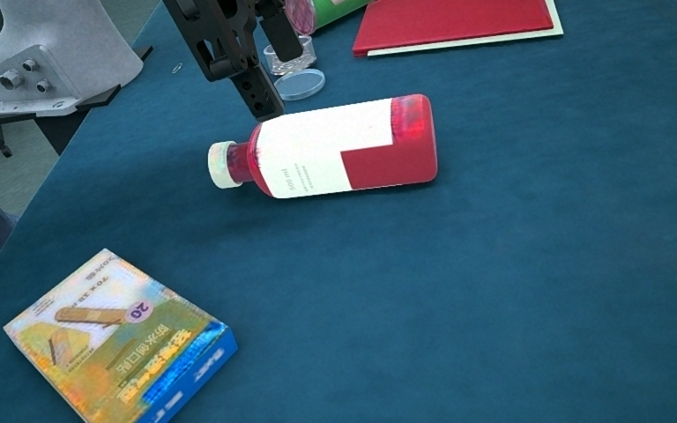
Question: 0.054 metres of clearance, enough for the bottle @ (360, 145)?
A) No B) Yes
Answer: A)

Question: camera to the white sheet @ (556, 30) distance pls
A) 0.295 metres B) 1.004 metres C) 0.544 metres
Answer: C)

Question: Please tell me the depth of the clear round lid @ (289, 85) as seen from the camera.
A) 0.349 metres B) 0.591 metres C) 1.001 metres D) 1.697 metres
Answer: B)

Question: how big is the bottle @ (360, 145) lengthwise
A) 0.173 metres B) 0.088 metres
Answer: A)

